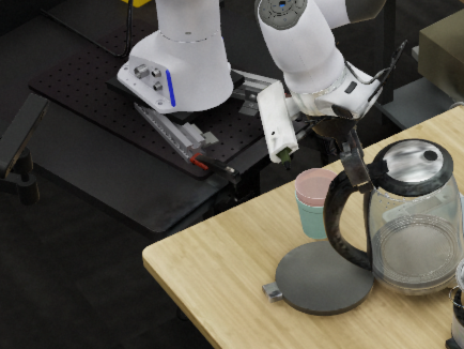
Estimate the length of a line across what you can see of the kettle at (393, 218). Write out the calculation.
Actual span ≈ 24.0 cm
Opposite edges: (380, 151), (408, 295)
Span in the image = √((408 − 380)² + (295 − 151)²) = 147 px
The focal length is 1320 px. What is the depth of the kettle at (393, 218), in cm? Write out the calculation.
Distance from the camera = focal length × actual span / span in the image = 1320 × 24.0 / 147 = 215.5 cm
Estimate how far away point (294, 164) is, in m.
3.500
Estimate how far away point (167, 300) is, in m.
3.100
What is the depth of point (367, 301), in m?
2.093
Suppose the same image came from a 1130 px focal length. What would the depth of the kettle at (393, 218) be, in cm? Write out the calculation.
Distance from the camera = focal length × actual span / span in the image = 1130 × 24.0 / 147 = 184.5 cm
